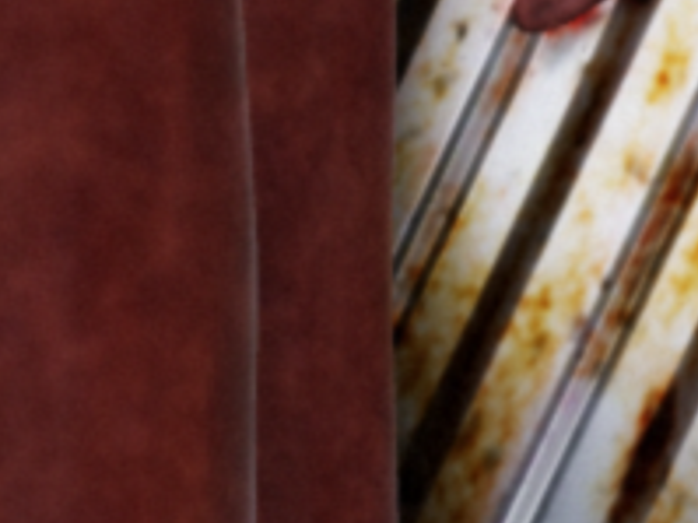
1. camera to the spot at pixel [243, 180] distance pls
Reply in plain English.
The estimated depth of the spot at pixel [243, 180] from the camera is 9 cm.
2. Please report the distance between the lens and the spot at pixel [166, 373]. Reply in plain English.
Along the camera's viewing axis, the spot at pixel [166, 373] is 8 cm out.
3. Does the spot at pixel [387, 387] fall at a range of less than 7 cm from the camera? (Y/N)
N
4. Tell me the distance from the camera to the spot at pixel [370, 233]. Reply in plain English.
The spot at pixel [370, 233] has a depth from the camera of 15 cm.
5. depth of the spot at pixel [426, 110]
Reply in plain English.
In this image, the depth of the spot at pixel [426, 110] is roughly 16 cm.
